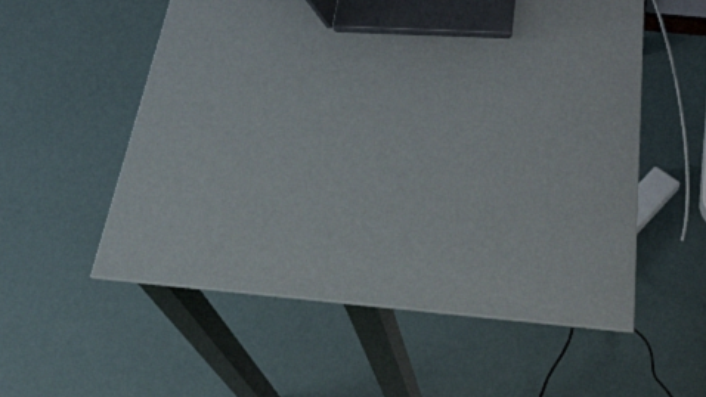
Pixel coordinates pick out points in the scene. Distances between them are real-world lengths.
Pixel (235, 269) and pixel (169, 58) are 0.315 meters apart.
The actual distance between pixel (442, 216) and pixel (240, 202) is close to 0.235 meters.
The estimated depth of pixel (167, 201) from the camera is 1.218 meters.
